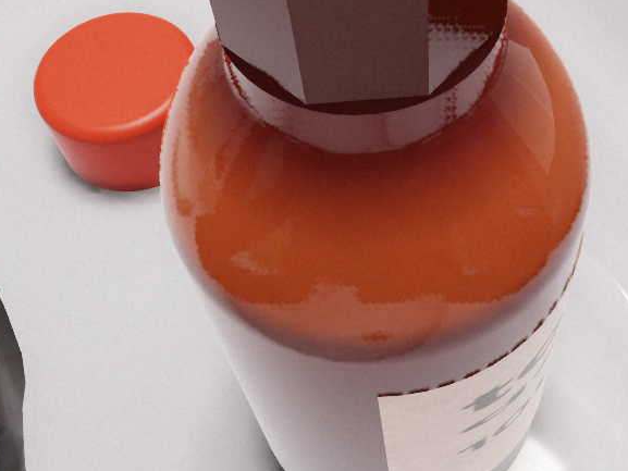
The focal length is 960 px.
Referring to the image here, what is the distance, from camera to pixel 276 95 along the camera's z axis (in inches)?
2.81

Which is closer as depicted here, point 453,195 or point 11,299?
point 453,195

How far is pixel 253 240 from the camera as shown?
8.0 cm

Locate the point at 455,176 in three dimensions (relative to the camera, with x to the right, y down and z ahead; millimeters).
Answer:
(11, -5, 75)

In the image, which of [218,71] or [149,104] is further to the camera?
[149,104]

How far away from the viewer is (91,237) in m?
0.17

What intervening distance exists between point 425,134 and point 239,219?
17mm

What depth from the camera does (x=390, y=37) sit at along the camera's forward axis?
0.06 metres

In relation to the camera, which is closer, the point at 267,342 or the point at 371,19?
the point at 371,19

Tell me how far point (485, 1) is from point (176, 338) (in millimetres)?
104

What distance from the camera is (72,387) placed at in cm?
15.7

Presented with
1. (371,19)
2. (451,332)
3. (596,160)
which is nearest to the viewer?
(371,19)

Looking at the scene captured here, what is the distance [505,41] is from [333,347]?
0.098 ft

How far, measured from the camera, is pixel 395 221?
76mm

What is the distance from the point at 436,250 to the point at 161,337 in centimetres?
9.1

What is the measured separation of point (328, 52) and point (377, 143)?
1.0cm

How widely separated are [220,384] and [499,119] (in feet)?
0.29

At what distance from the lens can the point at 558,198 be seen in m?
0.08

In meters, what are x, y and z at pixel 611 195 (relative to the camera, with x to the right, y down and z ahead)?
(0.050, -0.007, 0.160)

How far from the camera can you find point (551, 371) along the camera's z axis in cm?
15.0

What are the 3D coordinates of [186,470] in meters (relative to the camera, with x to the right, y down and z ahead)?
(-0.019, 0.035, 0.149)

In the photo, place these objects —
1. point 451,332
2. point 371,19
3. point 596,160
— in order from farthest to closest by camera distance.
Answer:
point 596,160, point 451,332, point 371,19

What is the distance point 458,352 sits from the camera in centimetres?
8.7
